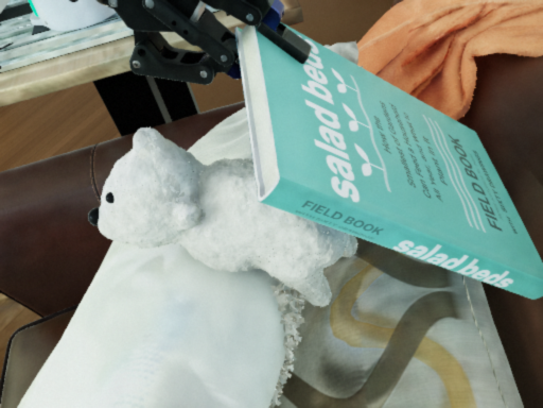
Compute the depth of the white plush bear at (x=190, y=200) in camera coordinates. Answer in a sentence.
From the viewpoint of this photo, the white plush bear at (x=190, y=200) is 365 mm away.
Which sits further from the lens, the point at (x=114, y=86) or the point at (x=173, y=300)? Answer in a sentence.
Comparing the point at (x=114, y=86) and the point at (x=173, y=300), the more distant object is the point at (x=114, y=86).
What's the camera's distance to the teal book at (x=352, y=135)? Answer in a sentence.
In camera coordinates, the teal book at (x=352, y=135) has a depth of 344 mm.
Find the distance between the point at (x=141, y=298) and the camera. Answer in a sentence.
The range from the camera to the point at (x=141, y=298) is 382 mm.
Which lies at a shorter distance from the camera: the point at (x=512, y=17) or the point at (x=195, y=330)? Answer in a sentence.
In this photo, of the point at (x=512, y=17) and the point at (x=195, y=330), the one closer to the camera is the point at (x=195, y=330).
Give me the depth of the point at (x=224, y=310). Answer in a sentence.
The camera sees the point at (x=224, y=310) at a depth of 356 mm.
